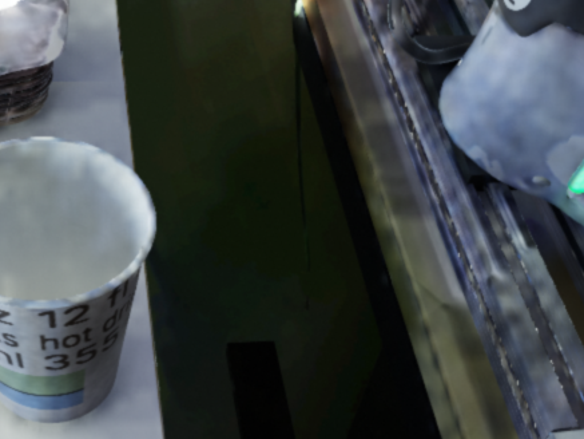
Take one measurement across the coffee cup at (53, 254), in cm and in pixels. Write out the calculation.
Physical size ≈ 12.2 cm
Edges: (1, 142), (114, 382)
Size in pixels = sqrt((114 - 1)^2 + (382 - 142)^2) = 265 px
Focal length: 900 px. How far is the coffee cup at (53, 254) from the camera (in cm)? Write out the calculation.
Depth = focal length * physical size / size in pixels = 900 * 12.2 / 265 = 41.4 cm
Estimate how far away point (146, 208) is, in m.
0.36
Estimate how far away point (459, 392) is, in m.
0.50
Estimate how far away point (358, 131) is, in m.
0.64
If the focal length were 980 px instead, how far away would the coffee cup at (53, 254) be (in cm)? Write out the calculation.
Depth = focal length * physical size / size in pixels = 980 * 12.2 / 265 = 45.1 cm
